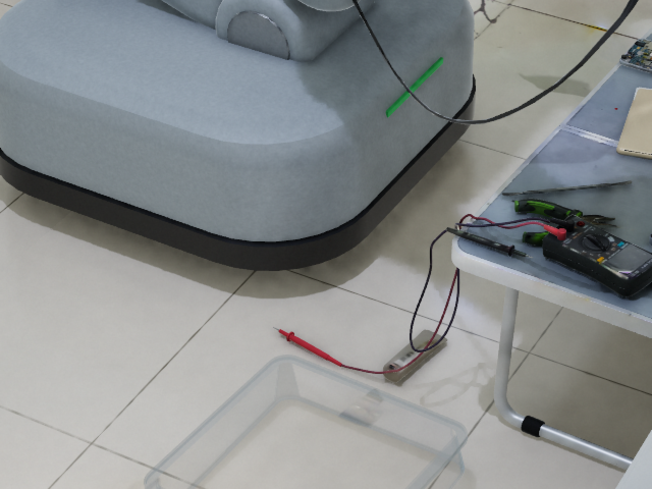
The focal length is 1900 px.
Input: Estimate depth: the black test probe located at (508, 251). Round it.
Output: 2.2 m
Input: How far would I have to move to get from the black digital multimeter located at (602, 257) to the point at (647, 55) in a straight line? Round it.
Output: 0.5 m
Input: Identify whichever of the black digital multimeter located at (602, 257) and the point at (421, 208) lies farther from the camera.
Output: the point at (421, 208)
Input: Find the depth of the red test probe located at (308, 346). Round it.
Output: 2.5 m
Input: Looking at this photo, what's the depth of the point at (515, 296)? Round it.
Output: 2.3 m
